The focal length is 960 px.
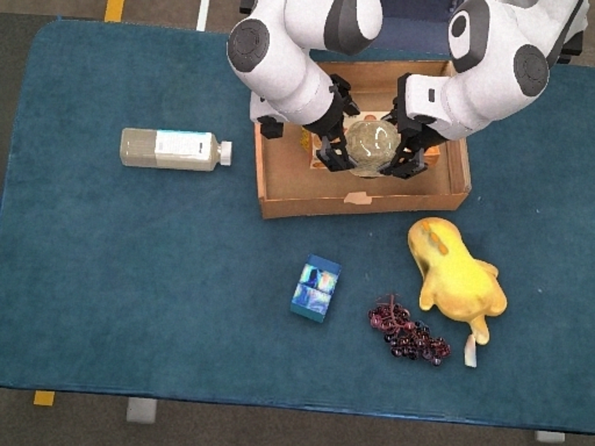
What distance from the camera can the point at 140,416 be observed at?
7.615ft

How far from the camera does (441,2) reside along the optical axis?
6.516ft

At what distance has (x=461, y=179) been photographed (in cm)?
168.6

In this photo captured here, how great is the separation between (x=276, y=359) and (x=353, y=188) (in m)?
0.35

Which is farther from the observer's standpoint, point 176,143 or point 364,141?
point 176,143

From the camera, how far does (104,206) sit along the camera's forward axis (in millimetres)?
1742

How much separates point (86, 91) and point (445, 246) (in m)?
0.73

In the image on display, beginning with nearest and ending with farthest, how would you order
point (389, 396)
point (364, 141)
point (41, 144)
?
point (364, 141) < point (389, 396) < point (41, 144)

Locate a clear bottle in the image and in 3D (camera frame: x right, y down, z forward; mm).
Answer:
(138, 148), at (-284, -134, 1723)

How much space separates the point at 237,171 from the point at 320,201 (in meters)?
0.20

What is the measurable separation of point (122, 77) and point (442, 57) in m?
0.62

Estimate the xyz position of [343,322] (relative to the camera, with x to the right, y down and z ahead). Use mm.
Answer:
(81, 175, 1691)

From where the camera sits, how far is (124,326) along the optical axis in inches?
65.81

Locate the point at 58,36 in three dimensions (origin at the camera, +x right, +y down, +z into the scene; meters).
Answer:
(-0.459, -0.359, 1.850)

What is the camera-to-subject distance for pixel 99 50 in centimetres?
184.4

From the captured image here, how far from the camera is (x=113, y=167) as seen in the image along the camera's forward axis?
1767 millimetres

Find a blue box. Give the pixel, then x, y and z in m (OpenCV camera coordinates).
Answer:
(317, 287), at (0.035, 0.110, 1.646)

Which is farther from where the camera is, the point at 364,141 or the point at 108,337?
the point at 108,337

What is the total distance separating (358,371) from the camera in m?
1.66

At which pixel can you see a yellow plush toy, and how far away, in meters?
(473, 288), 1.623 meters
